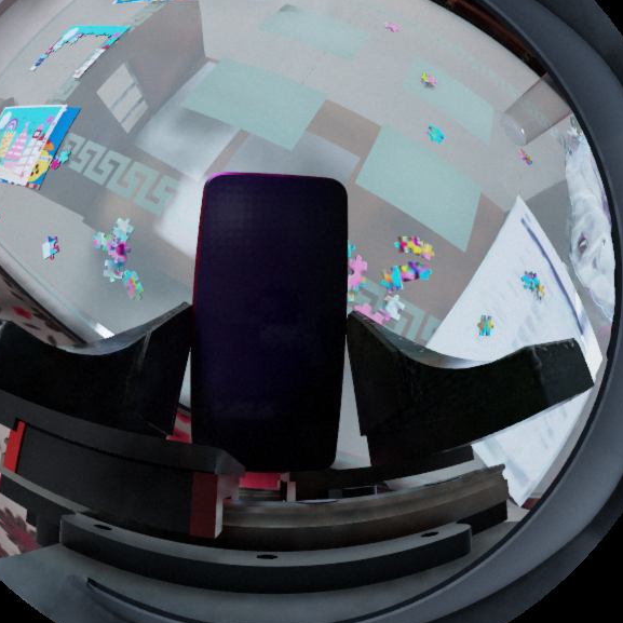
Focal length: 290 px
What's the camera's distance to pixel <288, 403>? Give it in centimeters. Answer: Looks like 14.6 centimeters.
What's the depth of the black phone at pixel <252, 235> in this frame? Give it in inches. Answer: 5.6 inches, roughly.
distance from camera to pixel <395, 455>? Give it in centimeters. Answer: It's 9.4 centimeters away.
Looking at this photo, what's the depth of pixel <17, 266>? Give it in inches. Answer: 20.4 inches, roughly.
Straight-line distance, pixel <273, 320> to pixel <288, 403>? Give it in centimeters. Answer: Looks like 4.5 centimeters.
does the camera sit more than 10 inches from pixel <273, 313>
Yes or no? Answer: no
